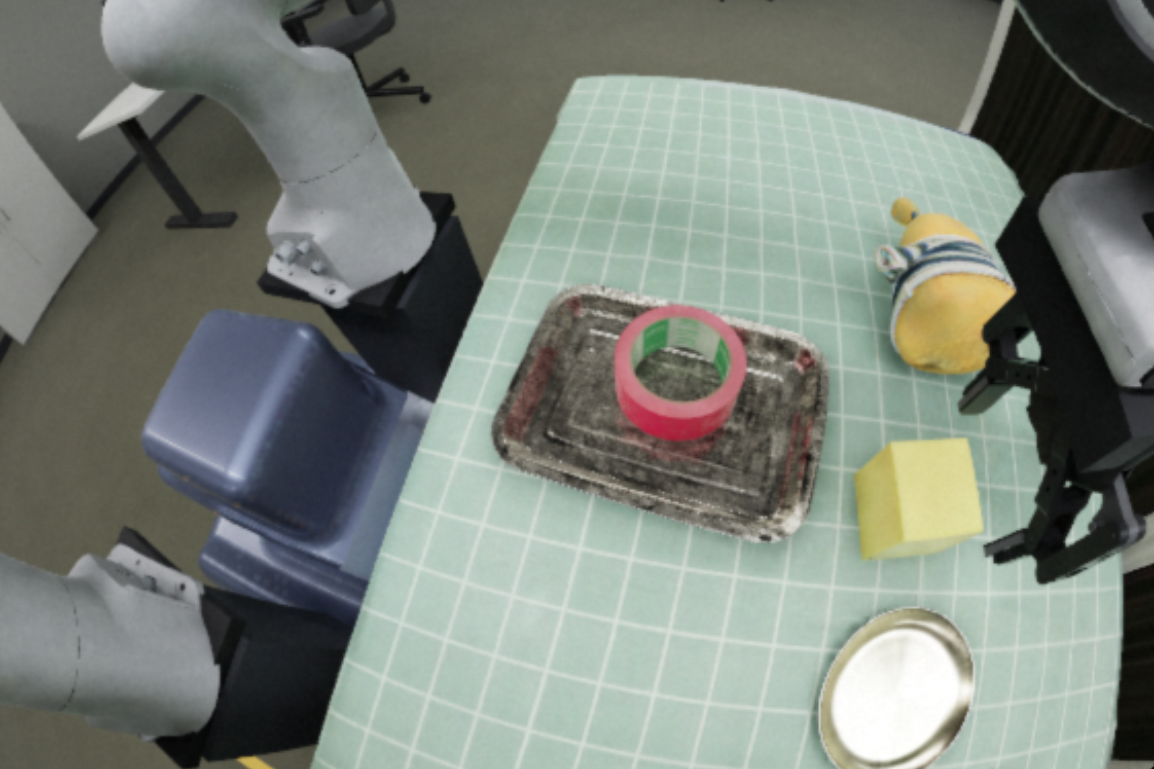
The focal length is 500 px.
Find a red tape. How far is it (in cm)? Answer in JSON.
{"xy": [698, 416], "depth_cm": 34.6}
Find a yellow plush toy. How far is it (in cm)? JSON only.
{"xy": [951, 317], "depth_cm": 30.5}
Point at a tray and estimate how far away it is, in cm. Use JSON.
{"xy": [568, 445], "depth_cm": 39.6}
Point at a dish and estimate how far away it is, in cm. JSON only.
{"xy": [912, 656], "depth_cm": 25.7}
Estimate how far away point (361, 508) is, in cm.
55.9
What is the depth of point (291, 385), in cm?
45.0
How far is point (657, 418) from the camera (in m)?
0.358
